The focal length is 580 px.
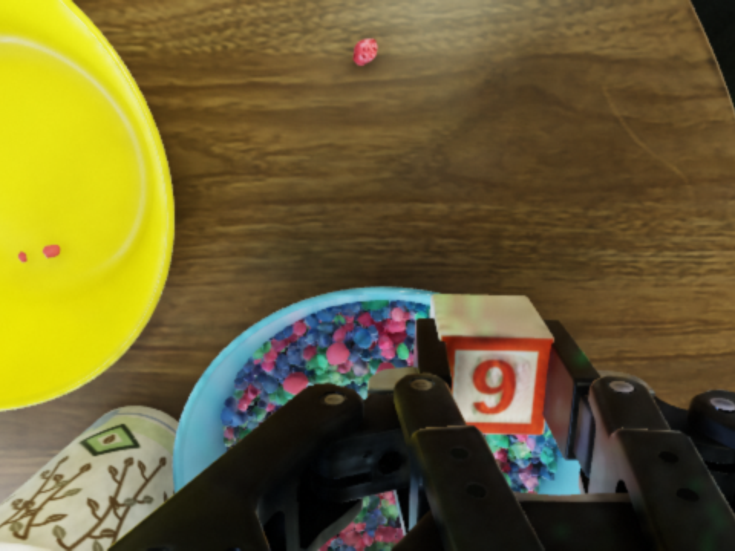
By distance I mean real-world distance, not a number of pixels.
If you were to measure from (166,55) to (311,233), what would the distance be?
0.099 m

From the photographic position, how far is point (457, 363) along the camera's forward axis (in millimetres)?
150

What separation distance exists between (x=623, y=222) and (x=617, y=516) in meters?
0.210

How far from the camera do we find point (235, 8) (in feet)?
0.811

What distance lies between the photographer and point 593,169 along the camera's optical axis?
0.865 ft

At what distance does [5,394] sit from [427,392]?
0.199 metres

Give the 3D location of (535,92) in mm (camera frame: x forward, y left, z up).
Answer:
(254, -74, 81)

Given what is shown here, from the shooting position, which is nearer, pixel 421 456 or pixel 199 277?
pixel 421 456

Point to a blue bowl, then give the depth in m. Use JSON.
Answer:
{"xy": [216, 383], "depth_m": 0.239}

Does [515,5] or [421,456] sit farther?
[515,5]

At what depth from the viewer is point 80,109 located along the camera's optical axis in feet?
0.849

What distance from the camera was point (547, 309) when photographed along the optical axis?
0.286 metres

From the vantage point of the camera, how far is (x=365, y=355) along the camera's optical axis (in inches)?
9.75

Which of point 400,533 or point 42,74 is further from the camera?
point 400,533

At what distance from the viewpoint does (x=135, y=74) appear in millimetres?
257

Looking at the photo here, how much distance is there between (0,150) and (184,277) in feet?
0.318

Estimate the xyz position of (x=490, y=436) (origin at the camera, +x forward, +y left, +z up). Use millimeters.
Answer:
(254, -54, -71)

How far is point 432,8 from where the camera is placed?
245 millimetres
